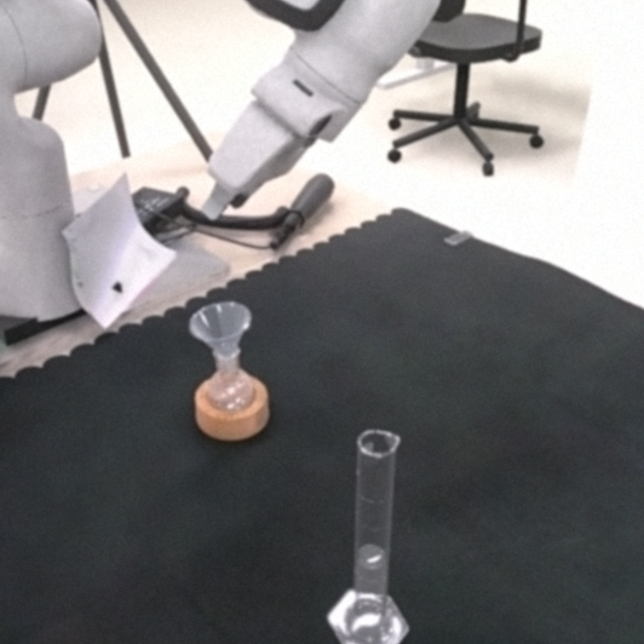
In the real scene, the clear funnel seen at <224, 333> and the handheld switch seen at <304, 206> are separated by 46.8 cm, point to point.
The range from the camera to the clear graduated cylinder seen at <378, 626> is 69.8 cm.
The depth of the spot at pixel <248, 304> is 112.4 cm.
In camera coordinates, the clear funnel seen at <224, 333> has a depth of 87.8 cm.
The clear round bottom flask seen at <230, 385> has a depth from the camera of 88.5 cm.
